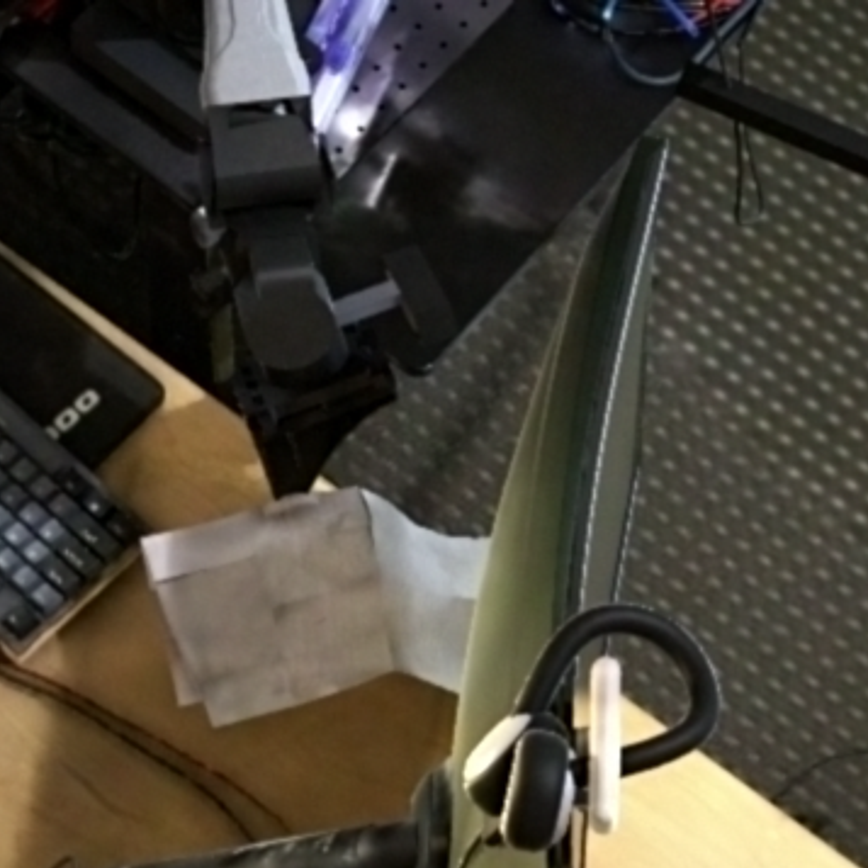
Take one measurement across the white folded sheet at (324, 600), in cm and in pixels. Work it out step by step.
Real span: about 13.5 cm
Opposite edges: (309, 493), (337, 692)
Span in pixels = sqrt((337 - 309)^2 + (692 - 493)^2) = 201 px
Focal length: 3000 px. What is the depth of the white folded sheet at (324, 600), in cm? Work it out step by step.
Depth = focal length * real span / span in pixels = 3000 * 13.5 / 201 = 201.5 cm
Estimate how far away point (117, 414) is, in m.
2.162
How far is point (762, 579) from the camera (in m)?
3.003
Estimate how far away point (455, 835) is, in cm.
163.2
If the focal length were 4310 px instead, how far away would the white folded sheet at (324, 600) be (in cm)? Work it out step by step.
Depth = focal length * real span / span in pixels = 4310 * 13.5 / 201 = 289.5 cm
